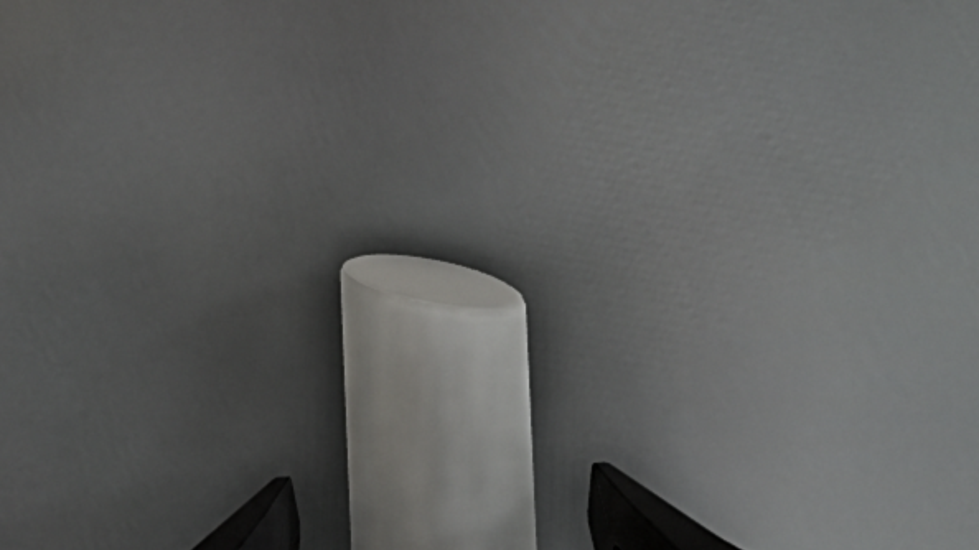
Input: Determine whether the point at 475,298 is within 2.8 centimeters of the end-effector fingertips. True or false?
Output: False.
